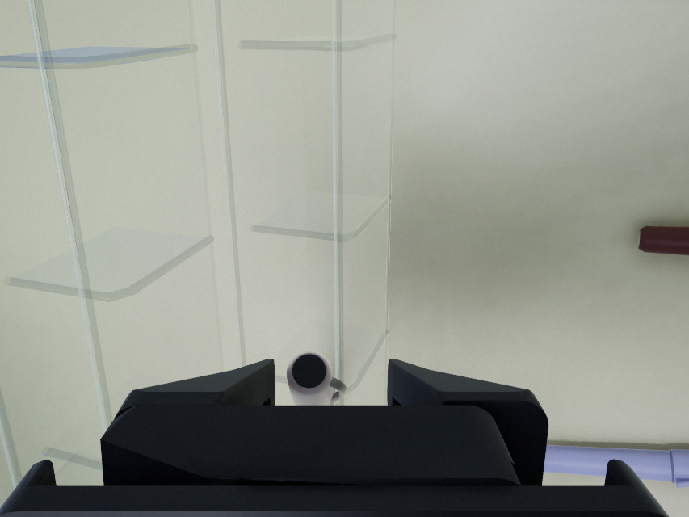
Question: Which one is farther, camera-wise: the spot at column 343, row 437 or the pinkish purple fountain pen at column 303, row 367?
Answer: pinkish purple fountain pen at column 303, row 367

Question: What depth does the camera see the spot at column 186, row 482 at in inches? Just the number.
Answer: 4.2

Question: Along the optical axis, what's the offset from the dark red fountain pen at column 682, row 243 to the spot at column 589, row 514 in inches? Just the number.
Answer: -5.4

